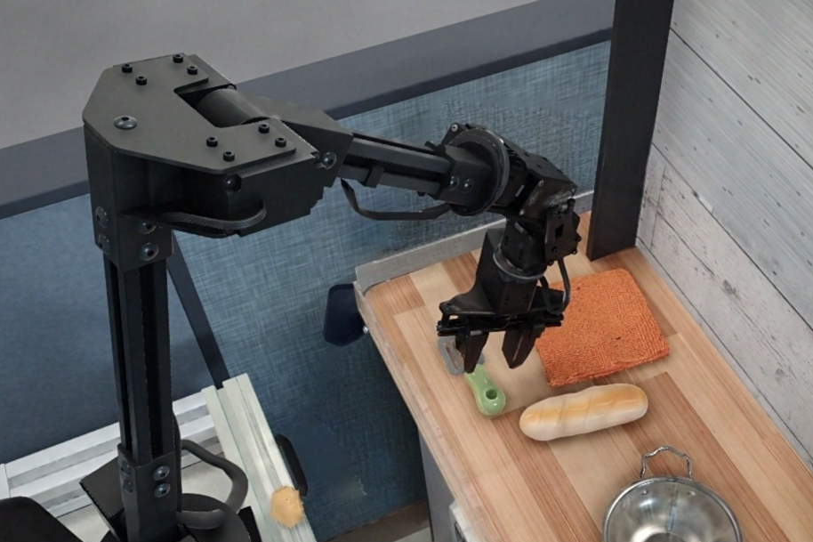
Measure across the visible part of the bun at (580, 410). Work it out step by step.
True size ~ 10.1 cm
Opposite edges: (520, 426), (645, 395)
Size in pixels = sqrt((645 - 520)**2 + (426 - 395)**2) = 129 px
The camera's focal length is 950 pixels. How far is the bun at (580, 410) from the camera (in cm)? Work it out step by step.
Depth = focal length * true size / size in pixels = 950 * 10.1 / 129 = 74.4 cm
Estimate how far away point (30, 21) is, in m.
2.017
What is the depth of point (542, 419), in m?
0.723
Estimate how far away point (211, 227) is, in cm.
38.8
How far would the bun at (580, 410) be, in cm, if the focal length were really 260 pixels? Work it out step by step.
Depth = focal length * true size / size in pixels = 260 * 10.1 / 129 = 20.4 cm
